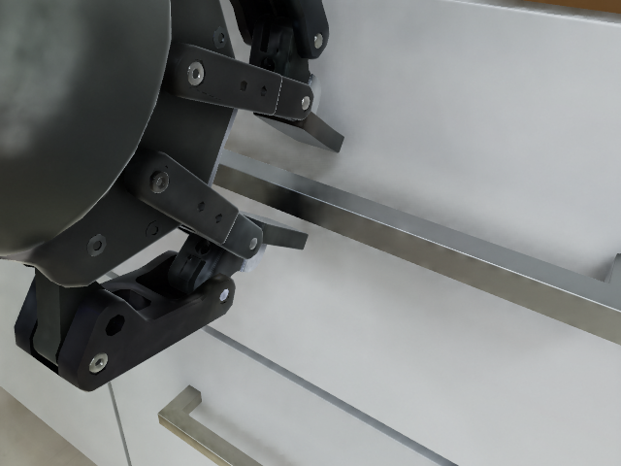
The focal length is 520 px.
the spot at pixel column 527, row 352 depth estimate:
8.3 inches
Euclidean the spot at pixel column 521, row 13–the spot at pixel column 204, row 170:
4.2 inches
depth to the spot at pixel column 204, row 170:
5.5 inches
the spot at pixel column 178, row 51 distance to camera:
4.4 inches
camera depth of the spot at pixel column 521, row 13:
6.2 inches
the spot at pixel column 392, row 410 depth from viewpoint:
10.7 inches
